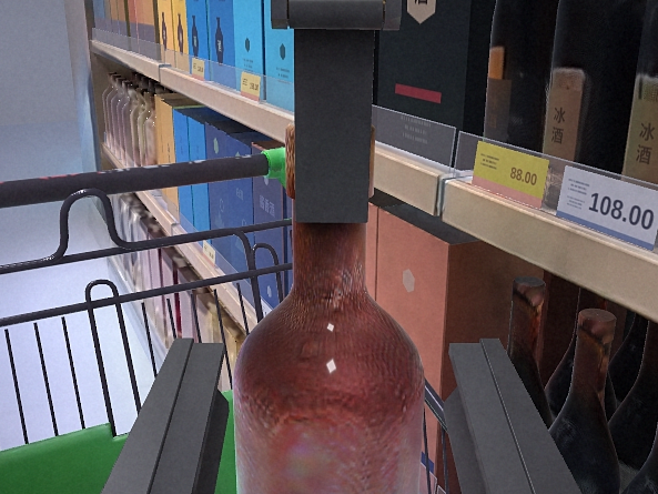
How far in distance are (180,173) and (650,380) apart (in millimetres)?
515

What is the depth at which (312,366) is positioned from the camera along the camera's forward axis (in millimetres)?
238

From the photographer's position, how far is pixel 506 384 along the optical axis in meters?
0.159

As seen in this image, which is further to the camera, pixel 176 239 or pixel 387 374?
pixel 176 239

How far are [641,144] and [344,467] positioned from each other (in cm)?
35.2

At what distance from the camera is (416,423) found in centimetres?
25.6

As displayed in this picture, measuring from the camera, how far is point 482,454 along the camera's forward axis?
0.140 metres

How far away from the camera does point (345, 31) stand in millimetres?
203

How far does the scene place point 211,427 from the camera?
0.552 ft

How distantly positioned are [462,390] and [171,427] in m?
0.063

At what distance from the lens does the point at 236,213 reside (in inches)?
53.36

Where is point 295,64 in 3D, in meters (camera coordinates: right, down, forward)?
(-0.010, -0.052, 0.206)

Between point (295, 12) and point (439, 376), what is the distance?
0.629 meters

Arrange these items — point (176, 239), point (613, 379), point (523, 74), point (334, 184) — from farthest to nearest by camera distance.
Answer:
point (613, 379) > point (176, 239) > point (523, 74) > point (334, 184)

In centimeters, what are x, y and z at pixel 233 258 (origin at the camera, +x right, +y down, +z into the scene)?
(-18.9, 2.2, 141.7)

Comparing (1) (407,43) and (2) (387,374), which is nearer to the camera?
(2) (387,374)

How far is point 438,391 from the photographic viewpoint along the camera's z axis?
770 millimetres
